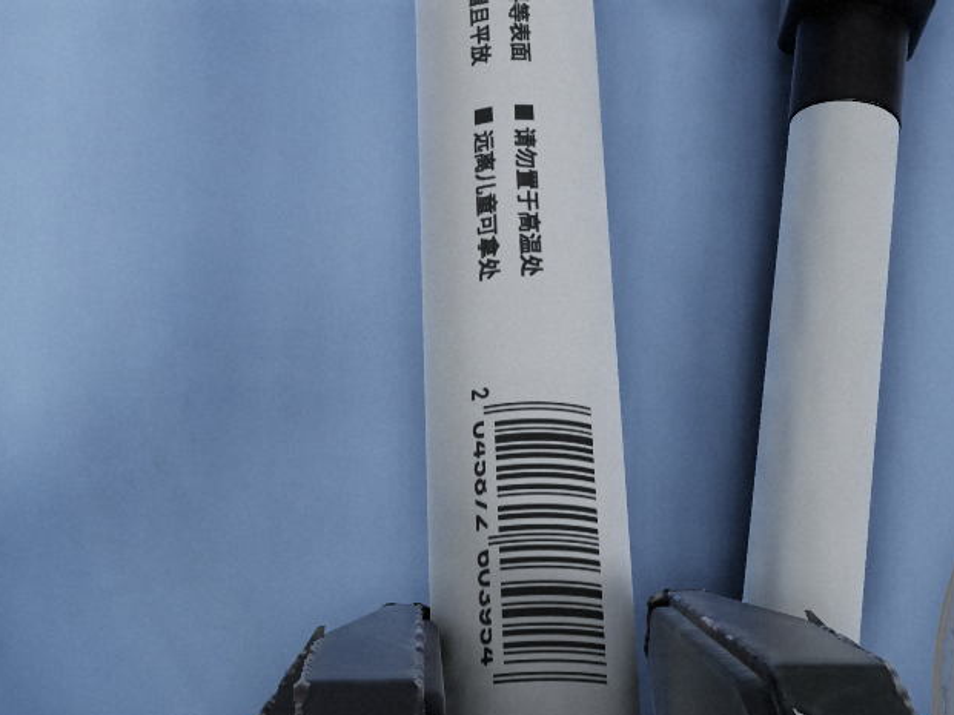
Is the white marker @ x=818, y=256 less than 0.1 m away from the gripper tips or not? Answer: Yes
